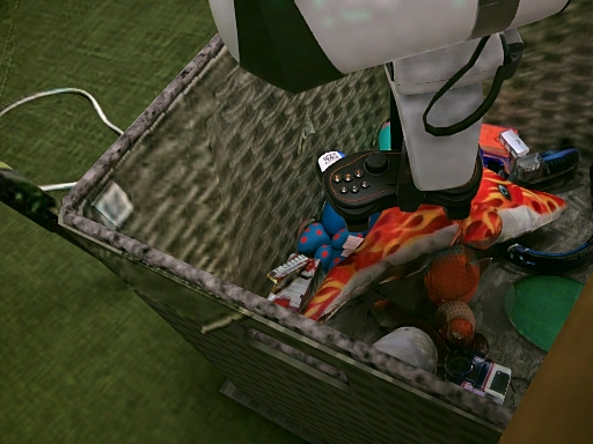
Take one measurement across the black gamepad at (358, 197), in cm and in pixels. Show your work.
Real span ≈ 7.3 cm
Opposite edges: (358, 151), (359, 232)
Span in pixels = √((359 - 358)² + (232 - 151)²) = 81 px
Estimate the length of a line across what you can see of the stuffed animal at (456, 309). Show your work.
Real span ≈ 10.6 cm
Opposite edges: (456, 345), (458, 245)
Span in pixels = √((458 - 456)² + (345 - 245)²) = 100 px
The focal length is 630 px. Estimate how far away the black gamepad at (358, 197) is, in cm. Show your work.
Depth = focal length × real span / span in pixels = 630 × 7.3 / 81 = 56.8 cm
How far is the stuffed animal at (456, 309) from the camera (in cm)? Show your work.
Depth = focal length × real span / span in pixels = 630 × 10.6 / 100 = 66.8 cm
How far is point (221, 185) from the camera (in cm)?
59.7
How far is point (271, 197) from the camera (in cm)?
66.8
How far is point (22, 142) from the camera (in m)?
1.062
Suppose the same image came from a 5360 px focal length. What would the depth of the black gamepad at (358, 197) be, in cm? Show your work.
Depth = focal length × real span / span in pixels = 5360 × 7.3 / 81 = 483.1 cm
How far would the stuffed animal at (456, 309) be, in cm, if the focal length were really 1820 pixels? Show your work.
Depth = focal length × real span / span in pixels = 1820 × 10.6 / 100 = 192.9 cm
